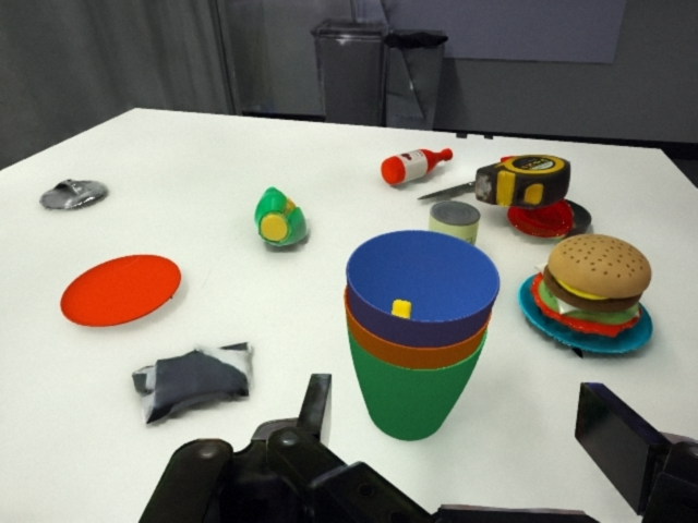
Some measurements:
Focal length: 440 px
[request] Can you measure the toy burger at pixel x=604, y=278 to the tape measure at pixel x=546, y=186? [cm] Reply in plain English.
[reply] Taking depth into account, the toy burger at pixel x=604, y=278 and the tape measure at pixel x=546, y=186 are 15.4 cm apart.
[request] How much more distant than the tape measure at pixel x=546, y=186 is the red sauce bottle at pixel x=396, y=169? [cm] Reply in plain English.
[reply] How much farther the red sauce bottle at pixel x=396, y=169 is than the tape measure at pixel x=546, y=186 from the camera: 10.6 cm.
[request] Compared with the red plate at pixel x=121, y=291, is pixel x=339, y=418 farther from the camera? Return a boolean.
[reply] false
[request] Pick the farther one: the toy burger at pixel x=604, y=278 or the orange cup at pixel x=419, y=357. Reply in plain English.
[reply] Given the toy burger at pixel x=604, y=278 and the orange cup at pixel x=419, y=357, the farther one from the lens is the toy burger.
